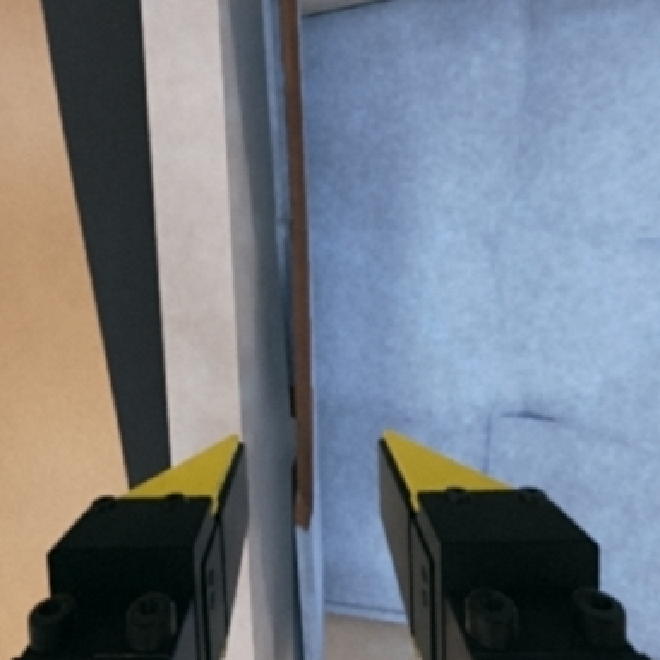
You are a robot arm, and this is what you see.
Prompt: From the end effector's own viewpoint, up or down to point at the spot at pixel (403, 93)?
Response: Up in the wrist-cam view.

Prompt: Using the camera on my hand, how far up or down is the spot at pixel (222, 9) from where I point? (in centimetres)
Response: Just 11.6 cm up.

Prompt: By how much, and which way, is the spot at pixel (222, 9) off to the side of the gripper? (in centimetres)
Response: 2.4 cm left, roughly.

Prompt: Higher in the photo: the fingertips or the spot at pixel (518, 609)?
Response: The fingertips are higher in the photo.

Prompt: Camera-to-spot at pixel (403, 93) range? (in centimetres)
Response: Roughly 17.2 cm from the viewpoint.

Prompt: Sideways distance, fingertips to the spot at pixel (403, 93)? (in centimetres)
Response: 3.3 cm right, approximately.

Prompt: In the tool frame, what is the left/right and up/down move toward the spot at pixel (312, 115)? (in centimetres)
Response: I'd say 0.1 cm right and 10.3 cm up.

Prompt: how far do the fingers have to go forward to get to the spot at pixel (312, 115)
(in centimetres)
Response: Something like 7.9 cm.

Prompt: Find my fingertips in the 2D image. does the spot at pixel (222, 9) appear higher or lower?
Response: The spot at pixel (222, 9) is higher in the 2D image.

